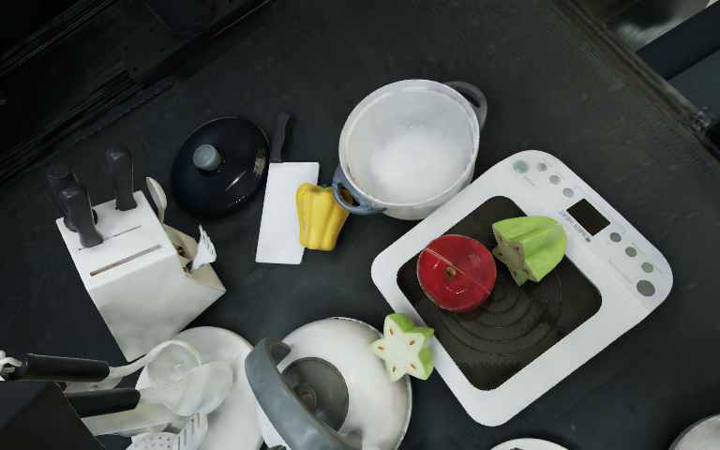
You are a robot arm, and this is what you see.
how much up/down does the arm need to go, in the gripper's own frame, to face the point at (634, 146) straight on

47mm up.

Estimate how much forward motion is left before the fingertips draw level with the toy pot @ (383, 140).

About 322mm.

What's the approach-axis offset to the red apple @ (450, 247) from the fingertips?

About 165mm.

